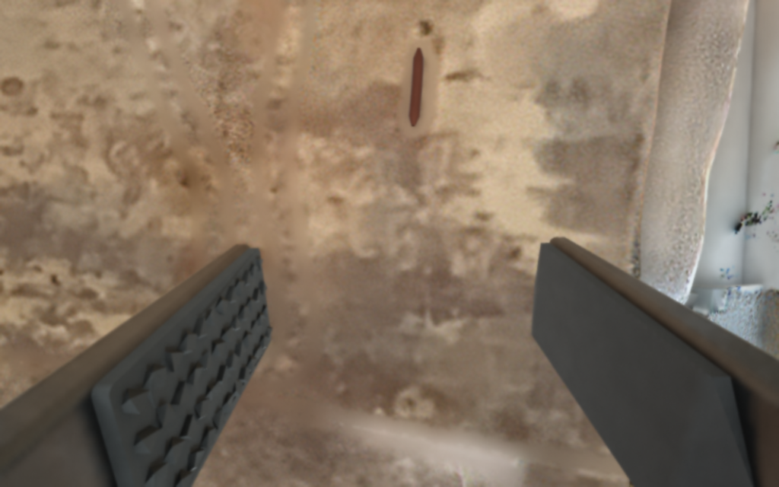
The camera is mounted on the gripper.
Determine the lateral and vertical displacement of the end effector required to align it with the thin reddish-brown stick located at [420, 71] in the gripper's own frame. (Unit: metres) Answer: right: 0.010 and up: 0.060
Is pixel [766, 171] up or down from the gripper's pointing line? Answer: up
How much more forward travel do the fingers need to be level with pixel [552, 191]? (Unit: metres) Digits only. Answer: 0.069
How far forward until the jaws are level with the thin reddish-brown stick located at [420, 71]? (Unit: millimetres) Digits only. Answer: 88
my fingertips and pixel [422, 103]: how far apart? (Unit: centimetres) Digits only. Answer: 10.0
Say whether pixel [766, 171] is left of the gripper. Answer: No.
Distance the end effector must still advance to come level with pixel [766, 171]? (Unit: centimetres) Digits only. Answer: 13.6
